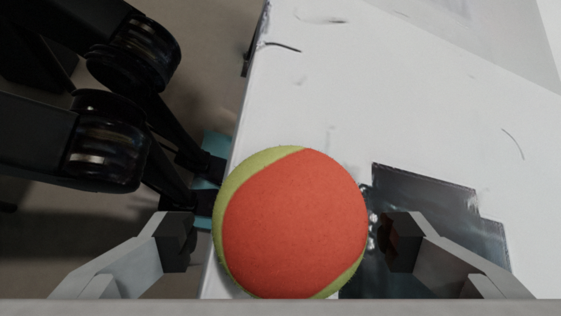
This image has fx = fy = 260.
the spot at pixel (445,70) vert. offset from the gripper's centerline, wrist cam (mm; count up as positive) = 45
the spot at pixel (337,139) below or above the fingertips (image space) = above
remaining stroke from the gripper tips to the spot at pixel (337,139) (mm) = 78
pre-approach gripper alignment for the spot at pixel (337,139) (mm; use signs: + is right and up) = [37, 9]
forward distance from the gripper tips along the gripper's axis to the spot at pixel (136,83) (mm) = 311
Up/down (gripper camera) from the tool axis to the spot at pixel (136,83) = up
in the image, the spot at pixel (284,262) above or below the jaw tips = below
